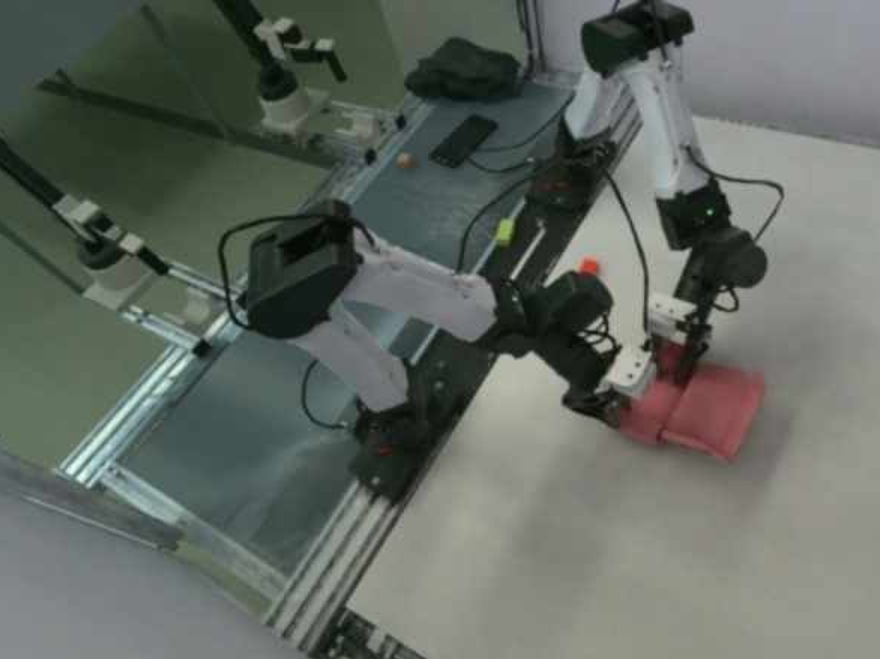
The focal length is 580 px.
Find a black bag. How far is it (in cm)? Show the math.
Position in the image: (484, 78)
Edges: (460, 101), (464, 39)
Span in the image = √((464 - 460)² + (101 - 39)²) = 62 px
Real span ≈ 13.5 cm
Depth = focal length · real span / span in the image = 580 · 13.5 / 62 = 126.3 cm
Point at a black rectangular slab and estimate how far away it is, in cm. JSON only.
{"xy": [476, 128], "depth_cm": 126.5}
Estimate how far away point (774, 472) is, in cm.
78.2
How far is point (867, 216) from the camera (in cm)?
97.8
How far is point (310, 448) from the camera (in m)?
0.924
